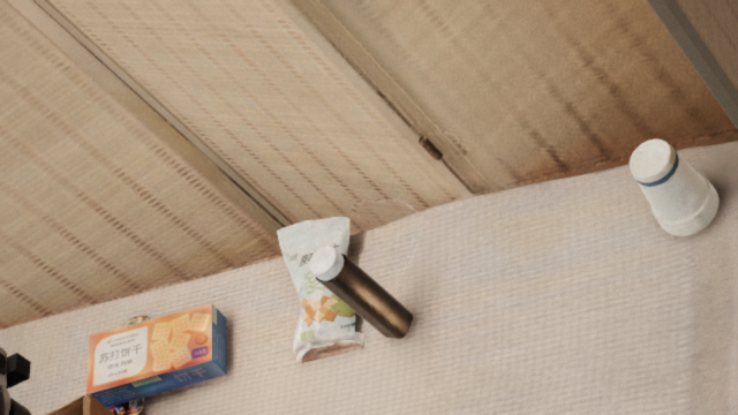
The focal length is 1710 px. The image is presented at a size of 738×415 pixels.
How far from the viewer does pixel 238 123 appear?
2.41 meters

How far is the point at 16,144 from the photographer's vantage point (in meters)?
2.49

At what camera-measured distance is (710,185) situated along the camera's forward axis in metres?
1.99

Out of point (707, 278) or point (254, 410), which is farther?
point (254, 410)

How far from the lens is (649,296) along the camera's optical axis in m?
1.98

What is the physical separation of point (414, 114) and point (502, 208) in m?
0.17

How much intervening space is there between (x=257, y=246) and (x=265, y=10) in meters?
0.77

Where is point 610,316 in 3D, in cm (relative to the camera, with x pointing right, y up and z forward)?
(28.2, -12.7, 199.9)

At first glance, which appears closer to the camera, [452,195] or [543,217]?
[543,217]

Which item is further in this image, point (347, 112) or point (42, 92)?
point (42, 92)

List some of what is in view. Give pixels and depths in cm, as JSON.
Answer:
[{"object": "orange cookie box", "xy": [188, 334], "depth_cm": 232.3}, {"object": "dark brown bottle", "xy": [356, 294], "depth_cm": 208.7}, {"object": "white bottle", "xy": [669, 200], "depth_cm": 195.9}]

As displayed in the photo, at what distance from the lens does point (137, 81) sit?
2.44 metres

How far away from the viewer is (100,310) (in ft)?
8.30

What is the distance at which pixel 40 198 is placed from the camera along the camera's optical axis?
2.56 m

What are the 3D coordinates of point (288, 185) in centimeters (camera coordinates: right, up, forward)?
(-11.9, 3.3, 254.8)

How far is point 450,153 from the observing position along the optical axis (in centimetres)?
220.5

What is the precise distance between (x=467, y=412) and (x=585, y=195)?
311 millimetres

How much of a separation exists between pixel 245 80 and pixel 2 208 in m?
0.52
